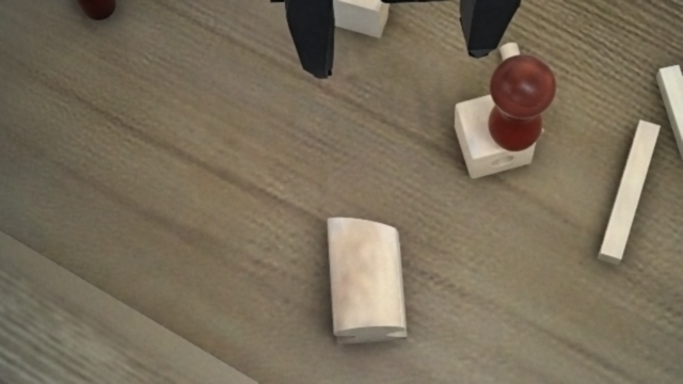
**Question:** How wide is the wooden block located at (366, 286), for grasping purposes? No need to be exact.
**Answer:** 3 cm.

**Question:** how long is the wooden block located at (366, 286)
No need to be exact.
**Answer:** 6 cm.

